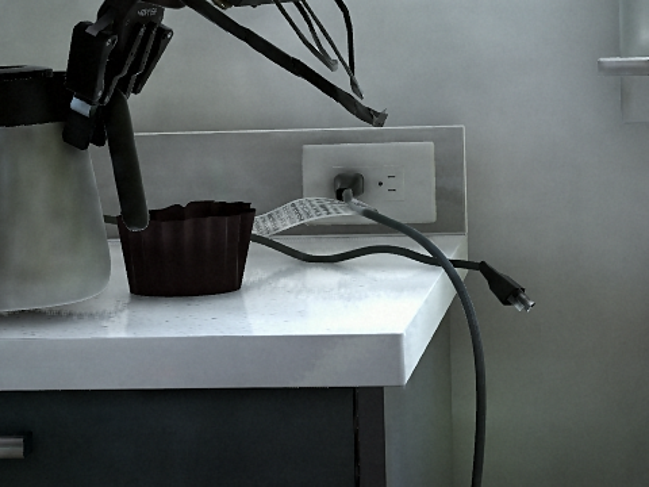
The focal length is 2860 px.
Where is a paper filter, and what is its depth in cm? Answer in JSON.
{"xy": [215, 250], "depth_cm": 229.5}
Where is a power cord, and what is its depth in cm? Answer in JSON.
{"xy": [338, 259], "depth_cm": 248.3}
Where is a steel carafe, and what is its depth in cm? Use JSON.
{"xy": [30, 209], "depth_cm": 216.1}
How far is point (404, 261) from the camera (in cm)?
248.2
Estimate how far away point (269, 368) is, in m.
2.069
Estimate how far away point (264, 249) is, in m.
2.614
